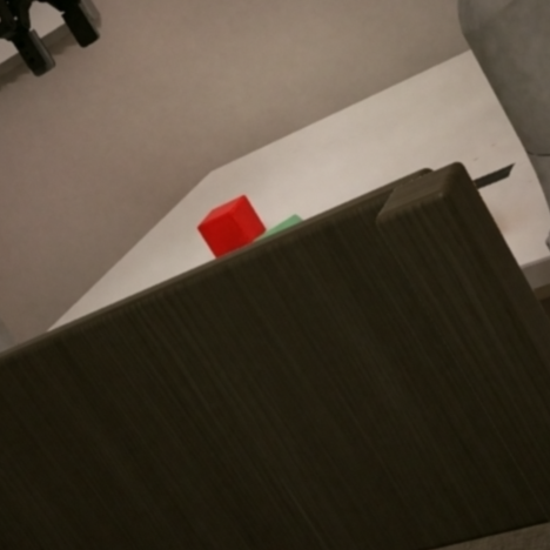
Input: Can you tell how far the spot at 287,47 is from the camera? Reply in plain English.
Output: Roughly 1.64 m.
Input: If you measured straight from the spot at 393,310 to the spot at 73,75 with a ruler, what would you get? Reply in plain English.
Output: 1.43 m
Input: In three-dimensional space, how far apart are the spot at 287,47 and the spot at 136,288? Reply in plain English.
Output: About 0.47 m apart.
Input: Calculate the distance from the spot at 167,65 to the spot at 33,183. Reply in plain English.
Output: Estimated: 0.36 m.
Input: I'm trying to tell which is farther from the camera, the spot at 34,529 or the spot at 167,65. Reply in plain English.
Output: The spot at 167,65 is further away.
Input: Check if the spot at 33,183 is closer to camera than the spot at 393,310.
Output: no
Input: Does the spot at 73,75 appear closer to the camera than the spot at 136,288 in this picture?
Output: no
